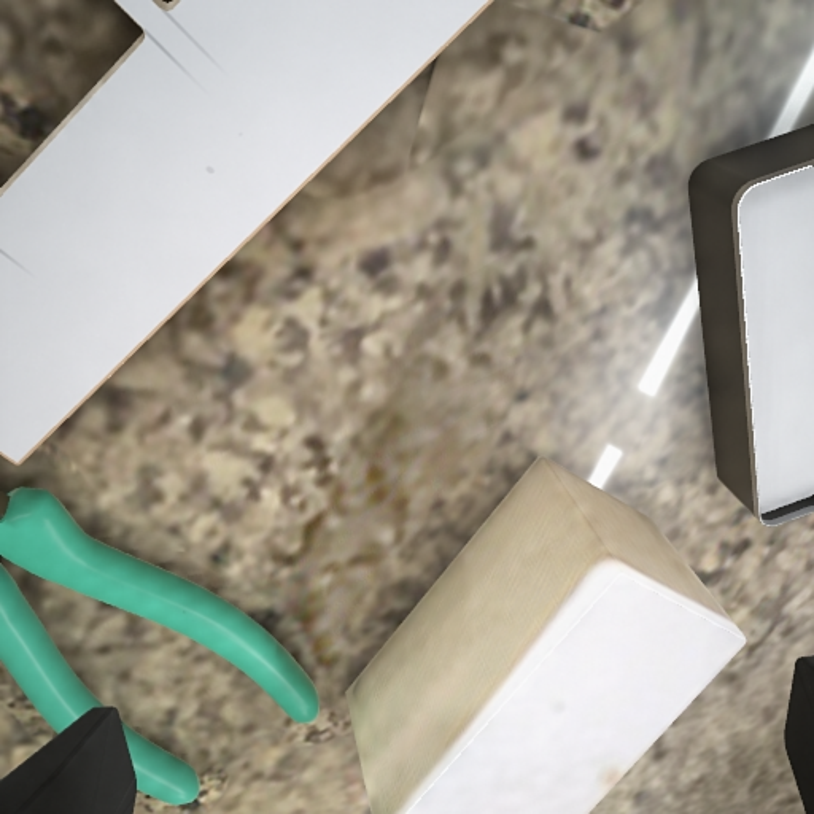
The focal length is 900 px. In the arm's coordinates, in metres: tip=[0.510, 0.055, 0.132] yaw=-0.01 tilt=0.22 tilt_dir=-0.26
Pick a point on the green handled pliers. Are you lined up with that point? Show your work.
Green handled pliers: at (127, 582)
Spot straight below the gripper: (313, 317)
Gap right in the picture ≈ -0.057 m
Gap up in the picture ≈ -0.061 m
Picture right, in the arm's axes = (cos(yaw), sin(yaw)) = (cos(-0.01), sin(-0.01)) = (1.000, -0.010)
Picture up, in the arm's axes = (-sin(yaw), cos(yaw)) = (0.010, 1.000)
Move = gap right · picture right + gap up · picture up = -0.057 · (1.000, -0.010) + (-0.061) · (0.010, 1.000) = (-0.058, -0.060) m
Goal = tip + move = (0.510, 0.055) + (-0.058, -0.060) = (0.452, -0.005) m
Length of the move = √((-0.058)² + (-0.060)²) = 0.083 m
Lined up (within 0.02 m)? 0.083 ≥ 0.02, so no
